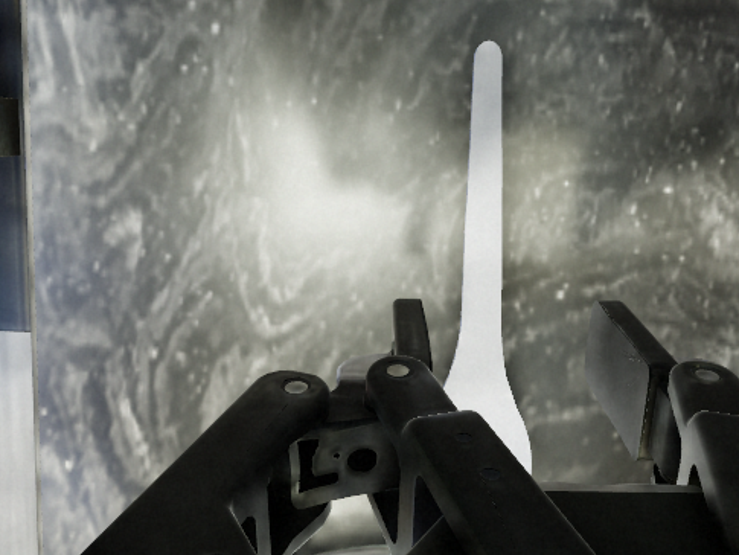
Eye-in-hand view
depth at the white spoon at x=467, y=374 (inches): 8.0
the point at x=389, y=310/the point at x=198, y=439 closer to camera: point at x=198, y=439
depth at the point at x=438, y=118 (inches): 7.7
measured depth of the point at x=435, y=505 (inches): 4.0
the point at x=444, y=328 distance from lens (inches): 8.2
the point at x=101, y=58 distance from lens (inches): 7.6
